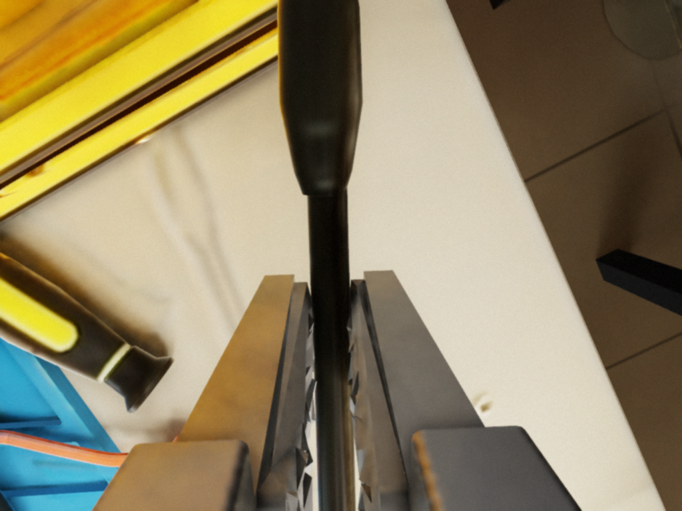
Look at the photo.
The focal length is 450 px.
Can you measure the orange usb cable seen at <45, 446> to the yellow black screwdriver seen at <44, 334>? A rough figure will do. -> I get 4 centimetres.
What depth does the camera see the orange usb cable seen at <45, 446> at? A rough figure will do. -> It's roughly 13 centimetres from the lens.
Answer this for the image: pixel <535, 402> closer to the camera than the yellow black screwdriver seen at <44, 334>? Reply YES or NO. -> NO
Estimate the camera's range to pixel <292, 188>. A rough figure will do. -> 13 centimetres or so.
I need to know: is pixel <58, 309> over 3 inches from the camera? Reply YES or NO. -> YES
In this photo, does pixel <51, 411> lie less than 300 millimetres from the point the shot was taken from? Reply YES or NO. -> YES
